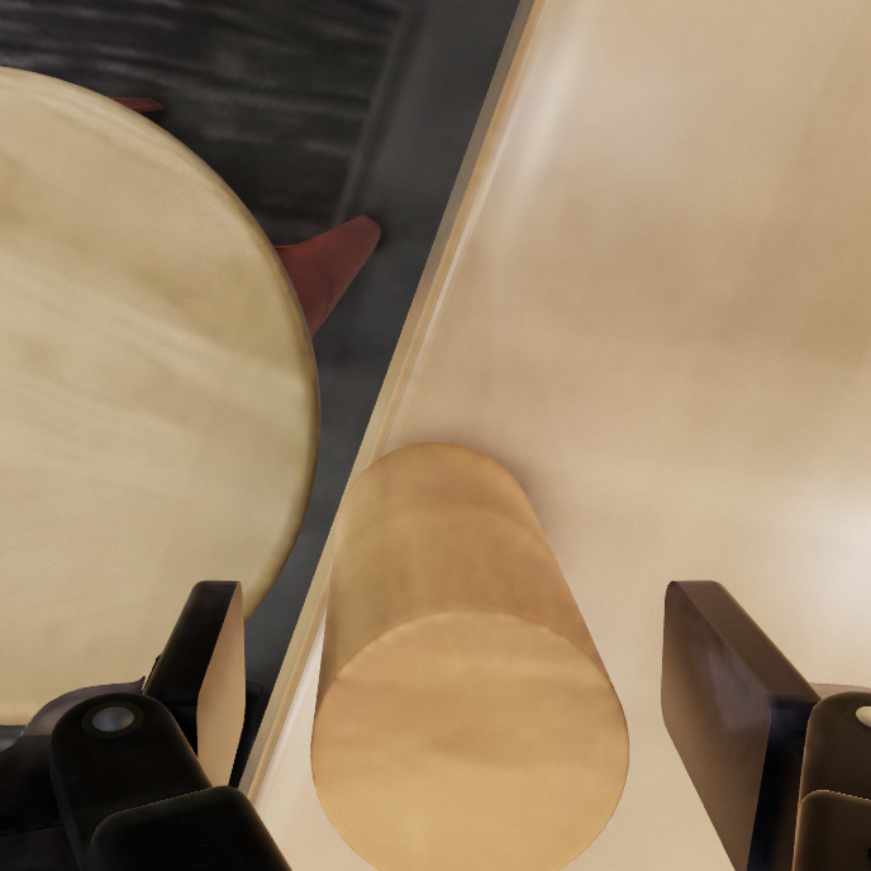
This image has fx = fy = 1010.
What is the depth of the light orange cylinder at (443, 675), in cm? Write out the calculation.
Real span ≈ 3.7 cm
Endpoints: (311, 734), (582, 614)
Span in the image = √((582 - 311)² + (734 - 614)²) = 296 px
Distance from the camera = focal length · real span / span in the image = 1010 · 3.7 / 296 = 12.6 cm
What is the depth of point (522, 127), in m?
0.18
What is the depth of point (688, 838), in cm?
20.9
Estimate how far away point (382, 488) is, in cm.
17.1
